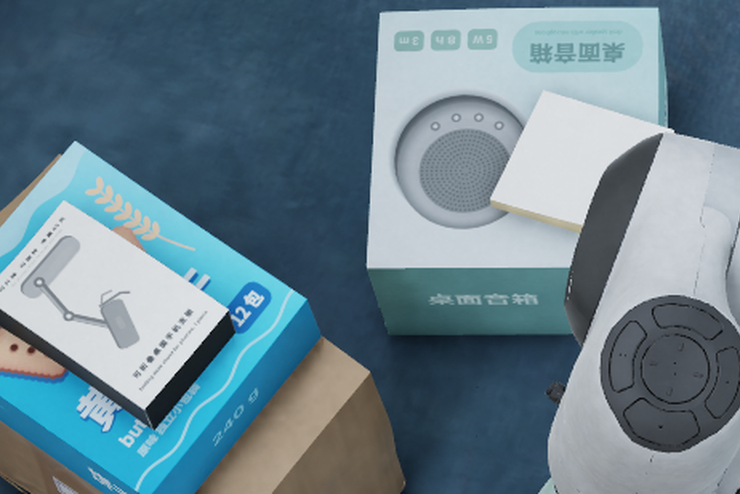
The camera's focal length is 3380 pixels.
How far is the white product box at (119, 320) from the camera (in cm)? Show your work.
Physical size ≈ 11.4 cm
Opposite edges: (19, 253), (200, 375)
Size in the image = √((200 − 19)² + (375 − 253)²) = 218 px
Depth = focal length × physical size / size in the image = 3380 × 11.4 / 218 = 176.8 cm
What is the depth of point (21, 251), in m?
1.733
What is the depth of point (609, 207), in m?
1.622
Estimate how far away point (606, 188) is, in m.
1.630
